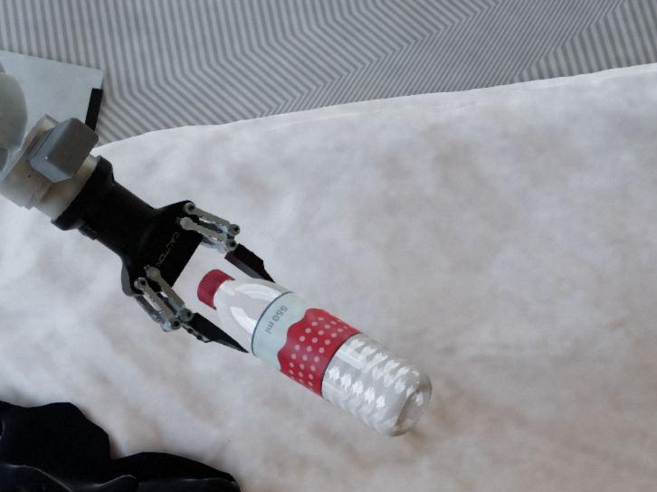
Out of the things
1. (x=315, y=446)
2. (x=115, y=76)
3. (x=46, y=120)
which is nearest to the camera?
(x=46, y=120)

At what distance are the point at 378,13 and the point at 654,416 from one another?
26.22 inches

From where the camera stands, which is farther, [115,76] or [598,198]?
[115,76]

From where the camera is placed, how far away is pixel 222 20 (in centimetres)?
188.3

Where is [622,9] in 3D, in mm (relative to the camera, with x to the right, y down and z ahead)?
(390, -314, 1953)

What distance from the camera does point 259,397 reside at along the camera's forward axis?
4.924 feet

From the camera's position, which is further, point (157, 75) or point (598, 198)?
point (157, 75)

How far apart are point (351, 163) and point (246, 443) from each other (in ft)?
1.106

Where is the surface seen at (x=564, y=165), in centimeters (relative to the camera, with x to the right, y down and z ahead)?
(26.6, -9.1, 166.2)

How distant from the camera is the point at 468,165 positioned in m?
1.646

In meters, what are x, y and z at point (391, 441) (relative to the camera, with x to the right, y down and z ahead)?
(0.064, 0.200, 1.500)

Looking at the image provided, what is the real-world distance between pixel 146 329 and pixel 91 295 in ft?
0.223

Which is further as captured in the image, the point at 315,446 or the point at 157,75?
the point at 157,75

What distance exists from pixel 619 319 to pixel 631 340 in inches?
1.01

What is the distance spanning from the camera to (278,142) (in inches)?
64.24

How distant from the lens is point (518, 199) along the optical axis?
1.637 meters

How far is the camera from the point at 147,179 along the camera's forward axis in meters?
1.591

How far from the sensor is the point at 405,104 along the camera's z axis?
69.48 inches

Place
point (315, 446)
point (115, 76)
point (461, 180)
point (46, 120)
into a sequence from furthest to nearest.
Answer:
point (115, 76), point (461, 180), point (315, 446), point (46, 120)

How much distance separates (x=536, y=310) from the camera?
1.575 metres

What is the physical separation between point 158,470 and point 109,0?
683 mm

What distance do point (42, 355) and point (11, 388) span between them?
0.146 feet

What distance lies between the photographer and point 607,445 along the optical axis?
1.532m
